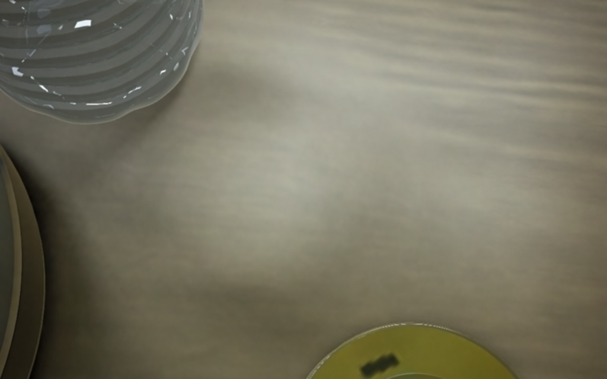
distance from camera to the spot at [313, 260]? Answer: Roughly 7.4 inches.
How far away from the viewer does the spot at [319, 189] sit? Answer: Roughly 7.7 inches.
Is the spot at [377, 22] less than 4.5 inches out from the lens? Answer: No.
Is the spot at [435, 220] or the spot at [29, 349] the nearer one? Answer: The spot at [29, 349].
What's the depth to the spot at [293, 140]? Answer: Roughly 7.8 inches.
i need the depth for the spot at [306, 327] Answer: Roughly 7.2 inches.
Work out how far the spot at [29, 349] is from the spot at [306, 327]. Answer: Roughly 2.7 inches.
